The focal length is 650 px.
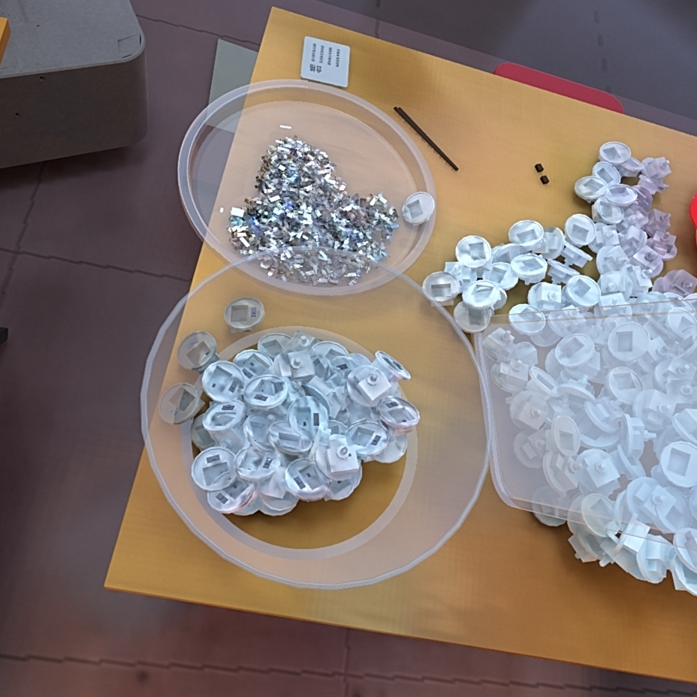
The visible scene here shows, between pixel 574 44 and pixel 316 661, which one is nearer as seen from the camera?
pixel 316 661

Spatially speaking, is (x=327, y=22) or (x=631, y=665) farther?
(x=327, y=22)

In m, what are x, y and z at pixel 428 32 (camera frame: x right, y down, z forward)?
(0.190, -0.751, 1.539)

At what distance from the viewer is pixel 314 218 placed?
1.902 feet

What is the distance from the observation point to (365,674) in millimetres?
946

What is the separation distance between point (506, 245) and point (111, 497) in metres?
0.687

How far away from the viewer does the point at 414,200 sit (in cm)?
61.9

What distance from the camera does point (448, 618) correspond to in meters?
0.483

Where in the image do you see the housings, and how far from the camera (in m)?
[308,423], 0.466 m

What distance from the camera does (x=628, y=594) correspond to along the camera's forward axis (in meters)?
0.526

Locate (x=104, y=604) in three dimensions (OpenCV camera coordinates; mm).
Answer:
(-340, 355, 899)

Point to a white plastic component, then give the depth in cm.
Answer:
(362,382), 46.6 cm

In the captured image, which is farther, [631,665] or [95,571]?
[95,571]

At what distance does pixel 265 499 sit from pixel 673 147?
2.092 feet

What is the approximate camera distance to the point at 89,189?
115.1 centimetres

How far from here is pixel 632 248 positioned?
64.8 cm

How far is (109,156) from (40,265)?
255 millimetres

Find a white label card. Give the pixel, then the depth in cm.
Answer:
(323, 67), 67.3 cm

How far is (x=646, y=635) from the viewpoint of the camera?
1.693ft

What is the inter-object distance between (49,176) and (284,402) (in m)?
0.900
